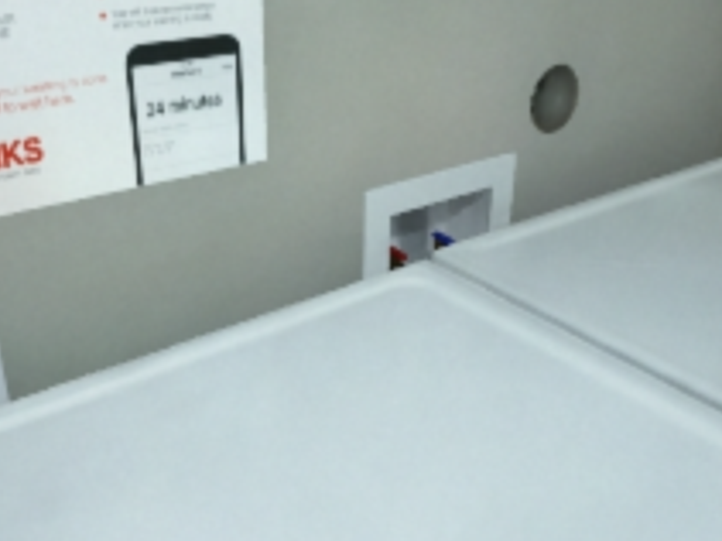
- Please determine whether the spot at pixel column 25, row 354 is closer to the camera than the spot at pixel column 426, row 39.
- yes
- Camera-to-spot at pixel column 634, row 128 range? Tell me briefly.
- I'd estimate 135.0 centimetres.
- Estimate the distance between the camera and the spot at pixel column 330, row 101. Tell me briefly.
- Maybe 95.0 centimetres.
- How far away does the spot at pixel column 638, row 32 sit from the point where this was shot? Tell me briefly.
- The depth is 126.2 centimetres.
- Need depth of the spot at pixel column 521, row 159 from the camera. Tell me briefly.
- Looks like 120.4 centimetres.
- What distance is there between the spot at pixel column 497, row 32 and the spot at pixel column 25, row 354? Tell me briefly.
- Estimated: 70.4 centimetres.
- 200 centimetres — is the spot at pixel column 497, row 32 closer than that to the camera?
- yes
